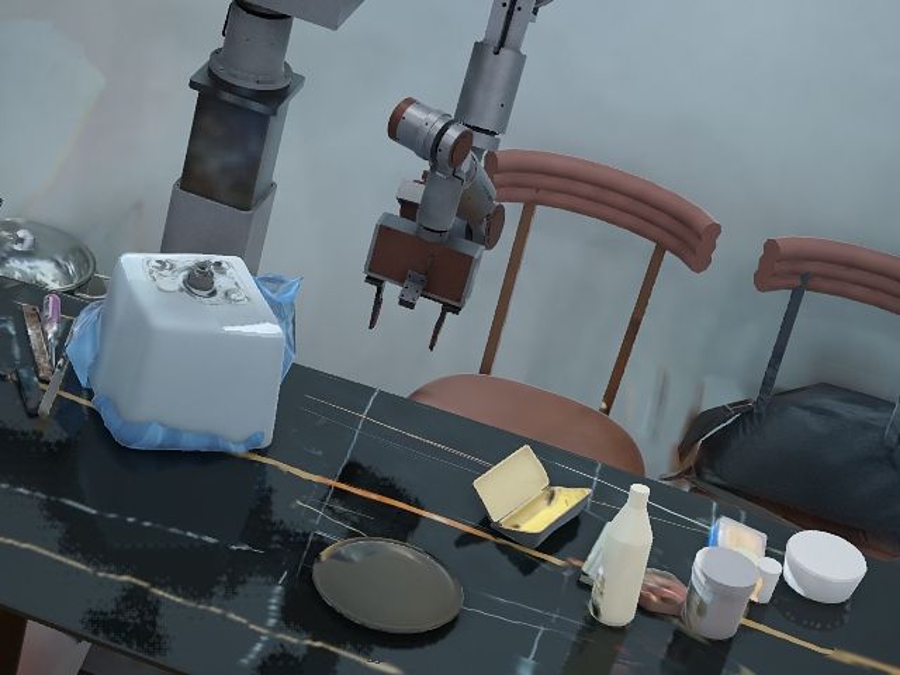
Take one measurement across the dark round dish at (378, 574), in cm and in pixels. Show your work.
Physical span ≈ 20.8 cm
Edges: (312, 566), (462, 603)
Span in pixels = √((462 − 312)² + (603 − 566)²) = 154 px
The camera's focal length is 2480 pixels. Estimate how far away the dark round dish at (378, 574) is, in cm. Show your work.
Distance from the camera = focal length × physical span ÷ span in pixels = 2480 × 20.8 ÷ 154 = 335.0 cm
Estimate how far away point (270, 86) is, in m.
3.935
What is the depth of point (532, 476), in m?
3.640
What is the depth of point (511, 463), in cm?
362.1
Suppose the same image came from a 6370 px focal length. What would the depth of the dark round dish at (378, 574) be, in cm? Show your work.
Distance from the camera = focal length × physical span ÷ span in pixels = 6370 × 20.8 ÷ 154 = 860.4 cm
